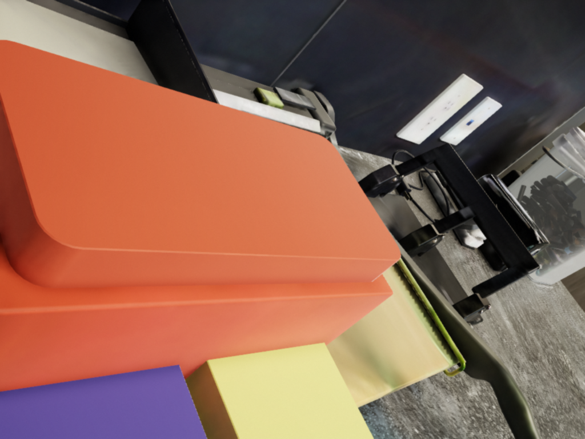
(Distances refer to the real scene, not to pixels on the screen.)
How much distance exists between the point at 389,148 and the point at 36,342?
0.919 m

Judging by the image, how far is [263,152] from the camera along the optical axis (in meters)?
0.252

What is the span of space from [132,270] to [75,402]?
5.9 cm

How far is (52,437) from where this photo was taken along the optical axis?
18.1cm

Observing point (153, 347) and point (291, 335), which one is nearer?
point (153, 347)

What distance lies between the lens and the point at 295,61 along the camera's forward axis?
712 millimetres

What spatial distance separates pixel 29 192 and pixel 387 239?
0.573 feet

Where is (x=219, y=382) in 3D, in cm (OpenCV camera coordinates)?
(-3.1, 6.9, 24.1)

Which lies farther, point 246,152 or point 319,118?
point 319,118

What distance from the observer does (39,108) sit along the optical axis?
172 mm

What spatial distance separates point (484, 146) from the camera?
4.046 feet

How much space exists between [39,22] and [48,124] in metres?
0.306

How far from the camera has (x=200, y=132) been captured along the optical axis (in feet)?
0.744

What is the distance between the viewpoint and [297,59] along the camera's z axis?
71.1 centimetres

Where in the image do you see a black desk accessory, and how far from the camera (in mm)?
[477,211], 798 mm

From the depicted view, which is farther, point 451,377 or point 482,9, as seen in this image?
point 482,9

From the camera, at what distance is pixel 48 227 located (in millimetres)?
146

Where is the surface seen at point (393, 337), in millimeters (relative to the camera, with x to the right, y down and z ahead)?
(100, 117, 566)
